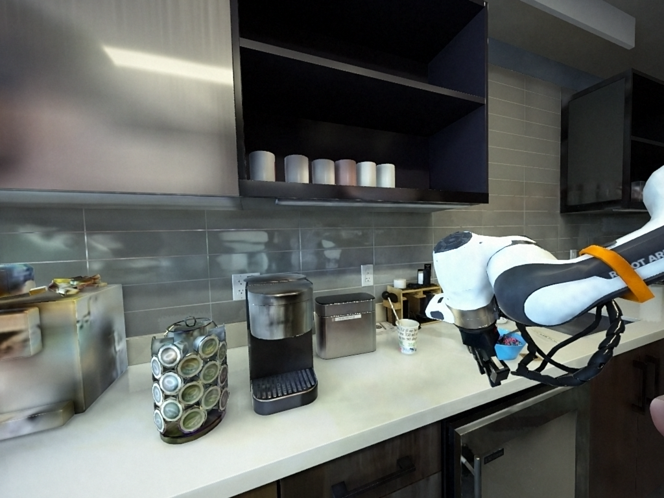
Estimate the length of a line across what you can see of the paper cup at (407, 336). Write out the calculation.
True span ~ 13.4 cm
Opposite edges: (407, 319), (407, 353)
Span in pixels = 353 - 319 = 34 px
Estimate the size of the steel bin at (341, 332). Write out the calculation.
True span ~ 24.0 cm
Opposite edges: (344, 293), (346, 356)
Span in pixels = sqrt((346 - 344)**2 + (356 - 293)**2) = 63 px
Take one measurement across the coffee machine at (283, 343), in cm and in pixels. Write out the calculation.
True span ~ 19.7 cm
Opposite edges: (248, 346), (312, 341)
Span in pixels = sqrt((312 - 248)**2 + (346 - 341)**2) = 64 px
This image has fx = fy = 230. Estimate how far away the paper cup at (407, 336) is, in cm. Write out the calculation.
Depth = focal length * true span / span in pixels = 230 * 13.4 / 34 = 90.6 cm
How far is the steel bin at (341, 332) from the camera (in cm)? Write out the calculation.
Depth = focal length * true span / span in pixels = 230 * 24.0 / 63 = 87.6 cm
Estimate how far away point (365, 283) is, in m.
1.209
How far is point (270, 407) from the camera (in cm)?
60.2
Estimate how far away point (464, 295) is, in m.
0.424
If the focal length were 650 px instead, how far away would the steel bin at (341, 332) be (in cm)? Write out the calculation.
Depth = focal length * true span / span in pixels = 650 * 24.0 / 63 = 247.6 cm
